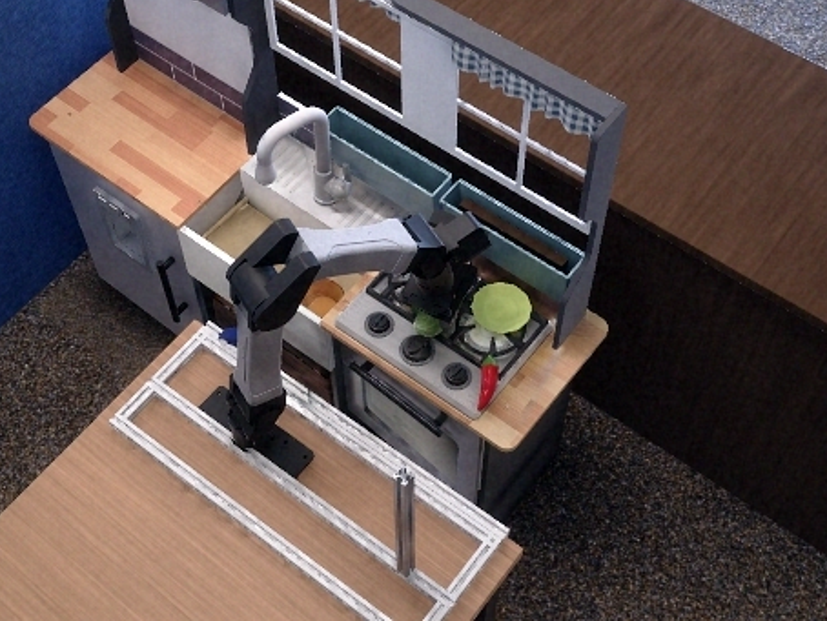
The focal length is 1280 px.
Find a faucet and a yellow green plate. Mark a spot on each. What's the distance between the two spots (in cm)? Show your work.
Faucet: pixel (321, 148), depth ≈ 214.0 cm
Yellow green plate: pixel (498, 308), depth ≈ 208.2 cm
Gap across the image ≈ 39.3 cm
Depth gap = 214.0 - 208.2 = 5.8 cm
Straight-line distance = √(gap across the image² + depth gap²) = √(39.3² + 5.8²) = 39.7 cm
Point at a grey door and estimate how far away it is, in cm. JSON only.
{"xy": [113, 246], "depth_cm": 251.9}
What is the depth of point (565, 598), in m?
2.385
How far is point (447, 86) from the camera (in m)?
1.911
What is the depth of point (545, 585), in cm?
240.0
